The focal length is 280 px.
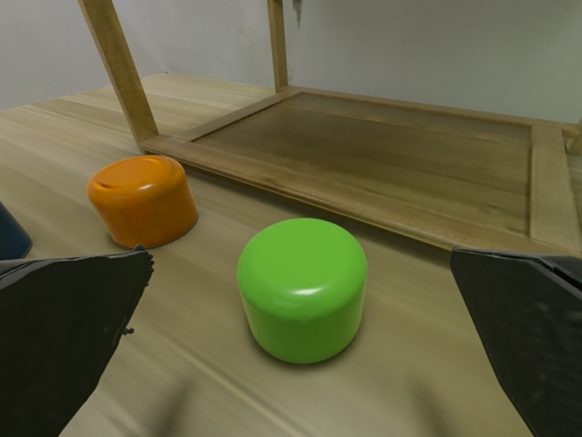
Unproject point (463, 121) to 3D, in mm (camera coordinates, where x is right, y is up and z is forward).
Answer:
(171, 95, 263)

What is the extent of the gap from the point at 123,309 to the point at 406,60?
386 millimetres

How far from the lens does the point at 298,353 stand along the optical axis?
0.107m

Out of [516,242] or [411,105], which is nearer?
[516,242]

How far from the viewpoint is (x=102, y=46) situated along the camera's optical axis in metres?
0.221

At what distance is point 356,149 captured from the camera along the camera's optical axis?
9.01 inches

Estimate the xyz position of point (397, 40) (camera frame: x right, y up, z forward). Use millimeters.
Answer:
(129, 211, 327)

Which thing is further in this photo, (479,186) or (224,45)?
(224,45)

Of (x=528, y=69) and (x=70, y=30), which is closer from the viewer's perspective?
(x=528, y=69)

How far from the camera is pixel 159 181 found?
164 millimetres

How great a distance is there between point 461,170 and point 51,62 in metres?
0.586

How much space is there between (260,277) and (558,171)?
0.216 metres

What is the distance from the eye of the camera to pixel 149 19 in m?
0.526

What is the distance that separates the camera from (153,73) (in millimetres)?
598

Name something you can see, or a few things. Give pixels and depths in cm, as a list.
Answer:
- green cylinder (317, 349): 10.6 cm
- orange cylinder (129, 228): 16.7 cm

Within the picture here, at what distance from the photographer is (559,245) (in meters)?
0.126

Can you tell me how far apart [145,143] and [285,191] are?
0.490 feet

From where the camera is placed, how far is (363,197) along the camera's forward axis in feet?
0.559
